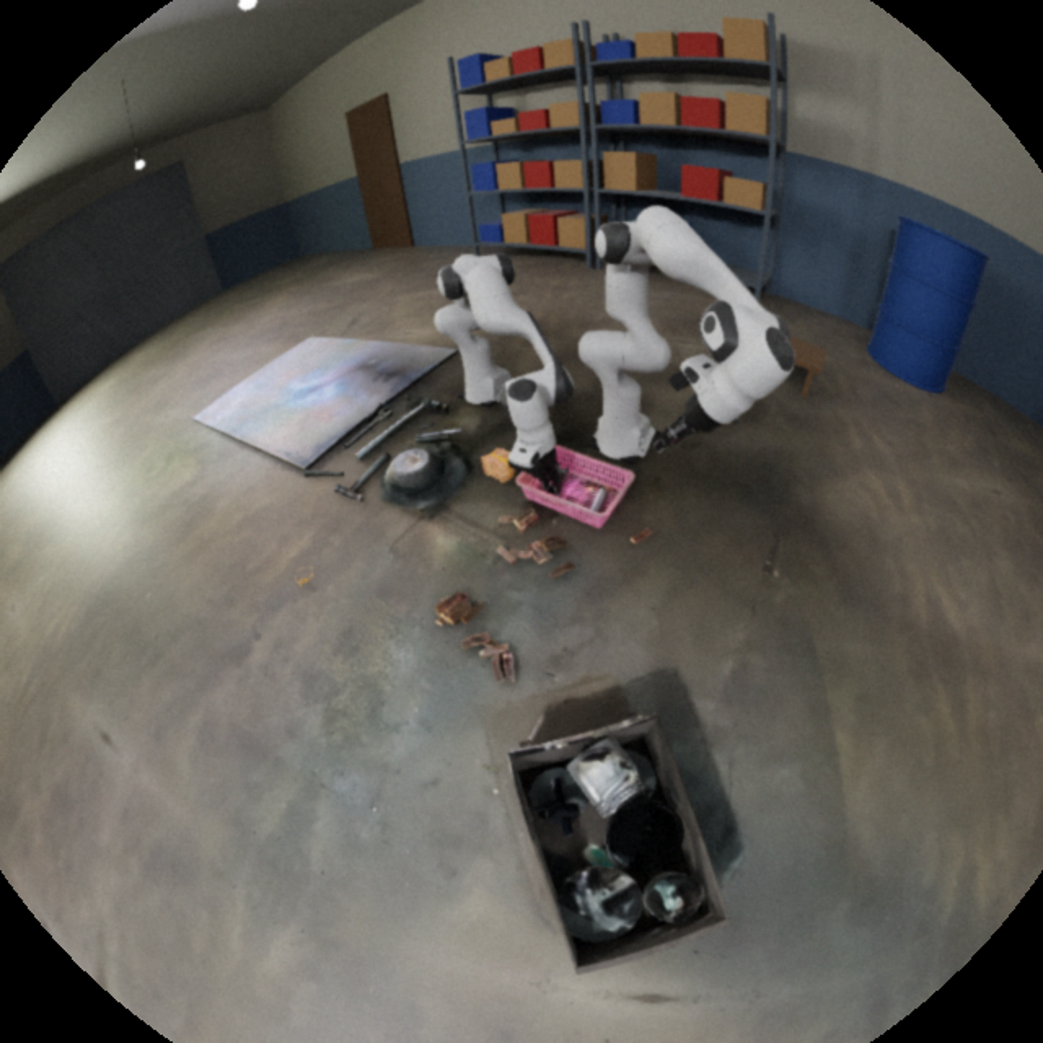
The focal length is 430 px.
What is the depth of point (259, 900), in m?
0.521
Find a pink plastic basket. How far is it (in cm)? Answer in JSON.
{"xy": [561, 501], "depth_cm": 111.3}
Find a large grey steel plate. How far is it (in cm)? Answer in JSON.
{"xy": [352, 374], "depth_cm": 190.1}
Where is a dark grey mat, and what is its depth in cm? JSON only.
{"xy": [457, 458], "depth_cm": 133.9}
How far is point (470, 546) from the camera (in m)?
1.126
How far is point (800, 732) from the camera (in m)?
0.695
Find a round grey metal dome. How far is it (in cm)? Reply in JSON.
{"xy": [421, 468], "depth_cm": 127.4}
